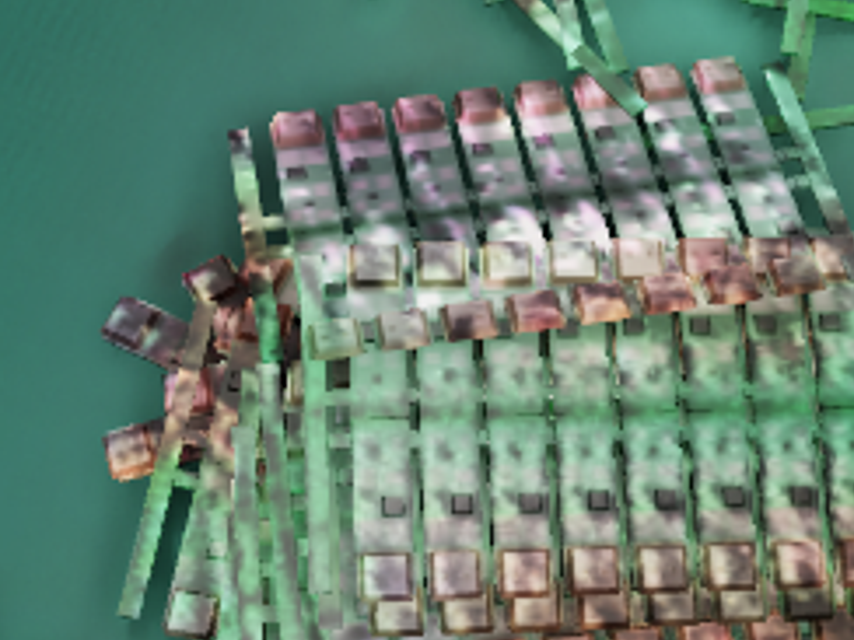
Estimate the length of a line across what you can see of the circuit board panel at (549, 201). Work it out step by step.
Actual size ≈ 11.0 cm
Edge pixels: (245, 244), (824, 164)
Size in pixels = √((824 − 245)² + (244 − 164)²) = 585 px
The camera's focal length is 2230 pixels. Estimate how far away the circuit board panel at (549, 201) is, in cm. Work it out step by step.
Distance = focal length × actual size / size in pixels = 2230 × 11.0 / 585 = 41.9 cm
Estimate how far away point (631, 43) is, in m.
0.446
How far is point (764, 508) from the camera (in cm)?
39.0
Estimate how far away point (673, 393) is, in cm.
39.5
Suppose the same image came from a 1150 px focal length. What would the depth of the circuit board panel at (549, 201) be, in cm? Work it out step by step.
Distance = focal length × actual size / size in pixels = 1150 × 11.0 / 585 = 21.6 cm
